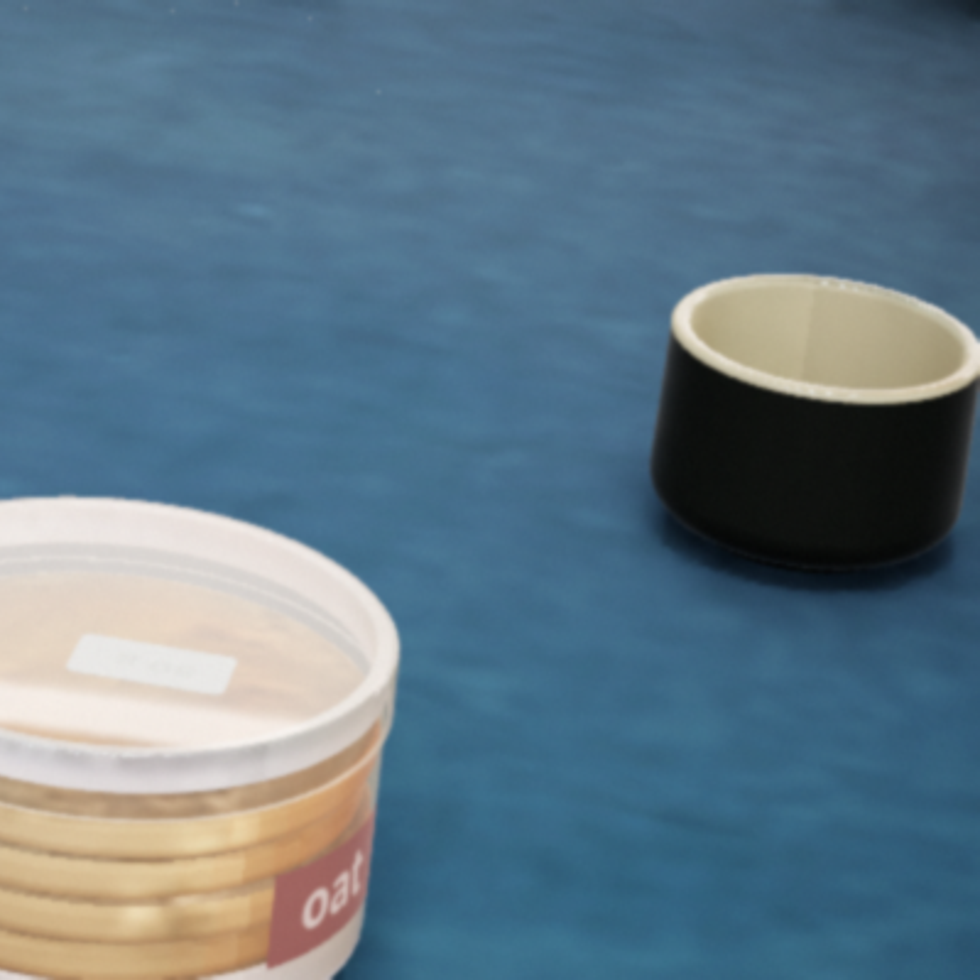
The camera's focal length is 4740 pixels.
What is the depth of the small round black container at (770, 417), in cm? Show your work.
Physical size ≈ 5.7 cm
Endpoints: (659, 400), (970, 448)
Size in pixels = sqrt((970 - 659)^2 + (448 - 400)^2) = 315 px
Depth = focal length * physical size / size in pixels = 4740 * 5.7 / 315 = 85.8 cm
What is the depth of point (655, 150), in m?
1.074
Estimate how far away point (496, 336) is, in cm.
96.6
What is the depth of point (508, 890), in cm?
75.6
